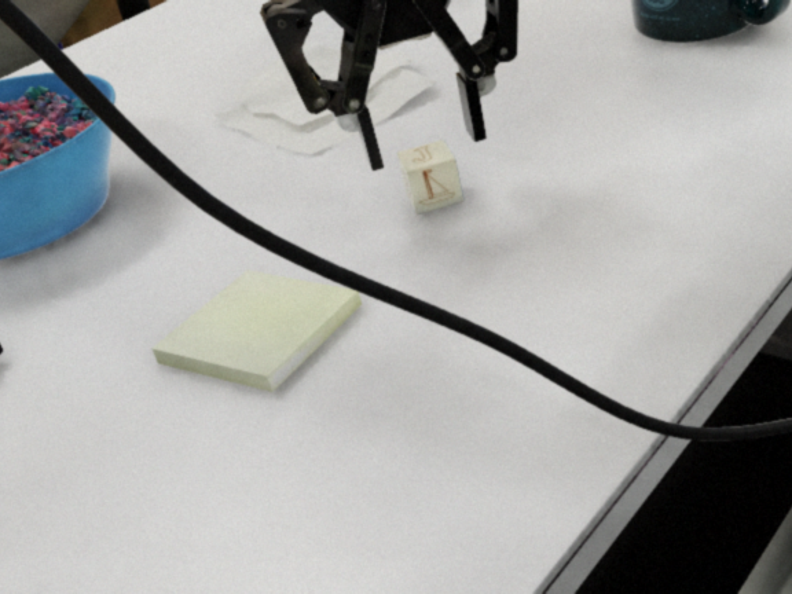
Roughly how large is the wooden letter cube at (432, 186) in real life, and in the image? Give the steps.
True span ~ 3.9 cm
Edges: (422, 146), (439, 208)
Apparent span = sqrt((439 - 422)**2 + (208 - 146)**2) = 64 px
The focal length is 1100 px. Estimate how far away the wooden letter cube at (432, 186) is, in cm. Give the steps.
Distance = focal length * true span / apparent span = 1100 * 3.9 / 64 = 67.0 cm
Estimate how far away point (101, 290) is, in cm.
63.7
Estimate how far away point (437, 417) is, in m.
0.496
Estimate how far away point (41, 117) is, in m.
0.743
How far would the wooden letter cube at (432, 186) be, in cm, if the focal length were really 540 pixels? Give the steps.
Distance = focal length * true span / apparent span = 540 * 3.9 / 64 = 32.9 cm
